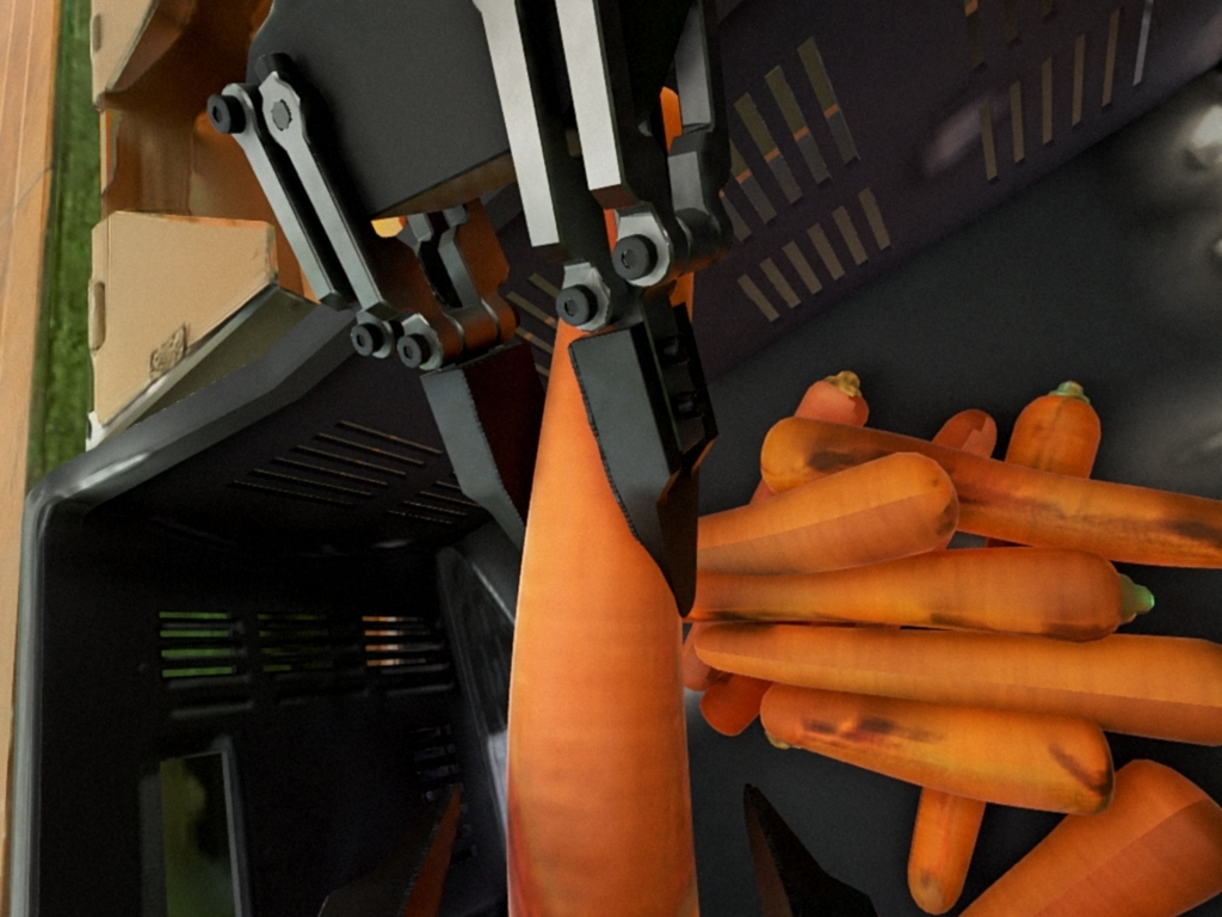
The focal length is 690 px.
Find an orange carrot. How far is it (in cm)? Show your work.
Location: (801, 518)
Edge pixels: (814, 481), (836, 569)
Span in pixels = √((836 − 814)² + (569 − 481)²) = 91 px
True span ≈ 3.9 cm
Distance = focal length × true span ÷ span in pixels = 690 × 3.9 ÷ 91 = 29.6 cm
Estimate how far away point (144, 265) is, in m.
0.353
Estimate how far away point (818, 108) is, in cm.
27.1
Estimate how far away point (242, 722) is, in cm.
34.2
